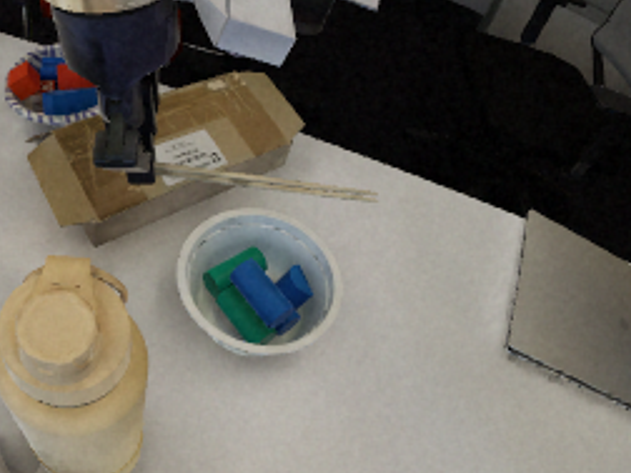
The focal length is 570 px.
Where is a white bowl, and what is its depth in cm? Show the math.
Position in the image: (216, 233)
Endpoints: (178, 281), (343, 281)
Size in the image = 343 - 178 = 165 px
Real size ~ 15.4 cm
Distance = focal length * real size / size in the image = 570 * 15.4 / 165 = 53.2 cm
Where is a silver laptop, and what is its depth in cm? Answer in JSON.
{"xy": [579, 314], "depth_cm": 60.0}
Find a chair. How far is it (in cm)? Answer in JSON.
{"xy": [552, 123], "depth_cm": 131.9}
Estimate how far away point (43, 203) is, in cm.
59.2
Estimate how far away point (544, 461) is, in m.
0.488
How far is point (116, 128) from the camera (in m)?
0.338
